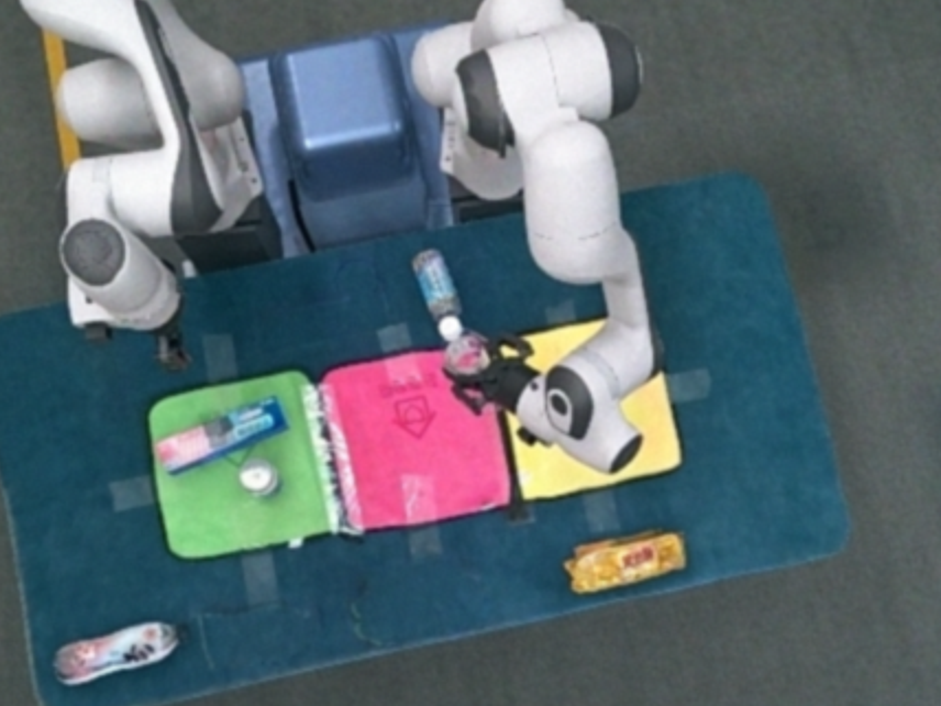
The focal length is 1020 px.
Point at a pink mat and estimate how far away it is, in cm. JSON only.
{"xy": [423, 445], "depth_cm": 172.6}
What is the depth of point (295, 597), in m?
1.684
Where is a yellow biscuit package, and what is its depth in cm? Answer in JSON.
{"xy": [612, 570], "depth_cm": 163.7}
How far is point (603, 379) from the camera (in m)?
1.338
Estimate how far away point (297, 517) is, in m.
1.701
